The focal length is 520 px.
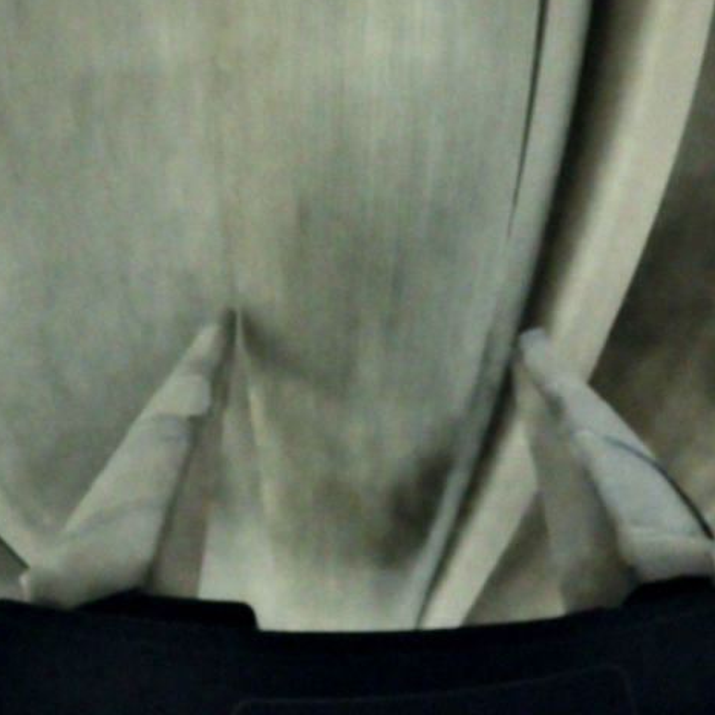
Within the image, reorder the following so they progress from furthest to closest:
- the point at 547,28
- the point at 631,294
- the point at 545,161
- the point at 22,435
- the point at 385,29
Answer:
the point at 631,294 > the point at 22,435 > the point at 545,161 > the point at 547,28 > the point at 385,29

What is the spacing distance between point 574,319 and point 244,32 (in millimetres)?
129

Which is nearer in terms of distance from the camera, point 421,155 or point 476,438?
point 421,155

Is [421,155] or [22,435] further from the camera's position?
[22,435]

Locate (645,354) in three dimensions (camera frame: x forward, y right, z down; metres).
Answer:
(0.297, 0.184, -0.004)

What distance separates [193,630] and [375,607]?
16.4cm

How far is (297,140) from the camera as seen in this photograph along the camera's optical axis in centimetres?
8.2

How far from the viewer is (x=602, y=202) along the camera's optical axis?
0.13 m

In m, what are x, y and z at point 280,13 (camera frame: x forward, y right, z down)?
(0.069, -0.011, -0.055)

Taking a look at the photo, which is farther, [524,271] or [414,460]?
[524,271]

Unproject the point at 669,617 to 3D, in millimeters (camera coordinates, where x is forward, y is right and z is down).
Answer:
(50, 39, 31)

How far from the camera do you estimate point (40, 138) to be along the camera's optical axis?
0.15 m

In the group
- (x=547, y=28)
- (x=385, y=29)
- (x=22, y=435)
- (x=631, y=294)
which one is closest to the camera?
(x=385, y=29)

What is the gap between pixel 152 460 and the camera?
0.08 meters

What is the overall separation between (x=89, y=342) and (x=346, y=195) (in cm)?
17.1

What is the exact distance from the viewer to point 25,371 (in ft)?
0.61

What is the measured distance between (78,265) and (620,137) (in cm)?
19.6

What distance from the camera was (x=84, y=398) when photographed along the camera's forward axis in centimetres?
21.8

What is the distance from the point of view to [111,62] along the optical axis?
0.516 ft

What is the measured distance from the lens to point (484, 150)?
0.08 m

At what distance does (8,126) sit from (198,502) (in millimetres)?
148

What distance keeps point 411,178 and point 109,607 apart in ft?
0.26

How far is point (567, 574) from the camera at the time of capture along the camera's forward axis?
0.09 m
